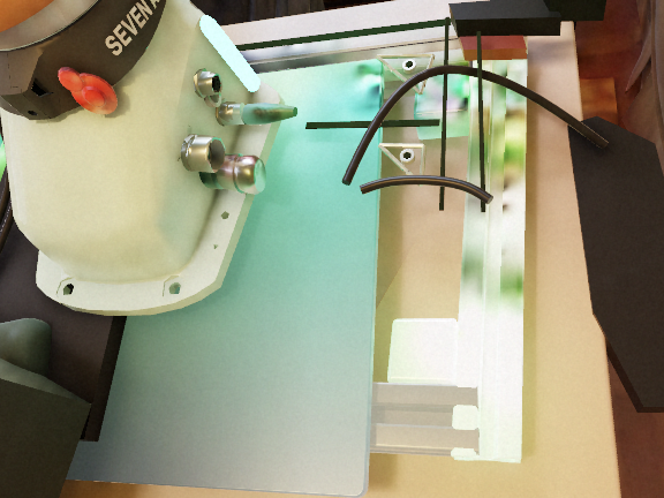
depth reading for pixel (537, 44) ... 47 cm.
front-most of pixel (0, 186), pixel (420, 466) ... Pixel (420, 466).
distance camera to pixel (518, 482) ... 35 cm.
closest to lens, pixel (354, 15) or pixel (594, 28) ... Pixel (354, 15).
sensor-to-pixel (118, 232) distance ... 35 cm.
